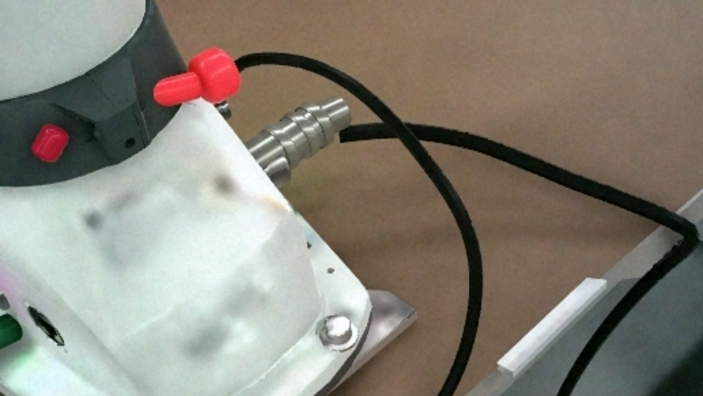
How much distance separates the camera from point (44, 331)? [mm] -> Roughly 417 mm.
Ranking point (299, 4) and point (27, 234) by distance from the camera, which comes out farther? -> Point (299, 4).
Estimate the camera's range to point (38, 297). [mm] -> Roughly 387 mm.
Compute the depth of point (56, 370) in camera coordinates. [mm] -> Roughly 424 mm.
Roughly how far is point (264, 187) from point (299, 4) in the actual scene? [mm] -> Roughly 311 mm.
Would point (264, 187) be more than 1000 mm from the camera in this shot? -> No.
